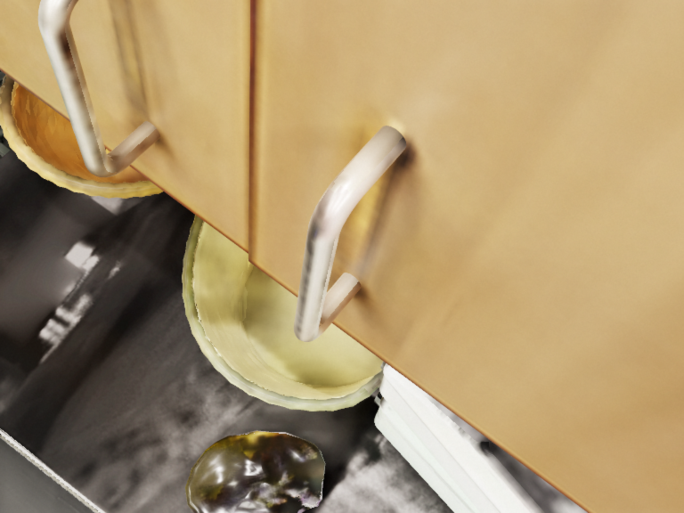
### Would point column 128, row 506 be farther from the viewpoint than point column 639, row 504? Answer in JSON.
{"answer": true}

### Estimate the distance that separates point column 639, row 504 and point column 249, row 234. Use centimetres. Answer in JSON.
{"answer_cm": 18.8}

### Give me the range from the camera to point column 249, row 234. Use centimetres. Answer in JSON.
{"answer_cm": 33.6}

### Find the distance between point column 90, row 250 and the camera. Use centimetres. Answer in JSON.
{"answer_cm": 55.8}

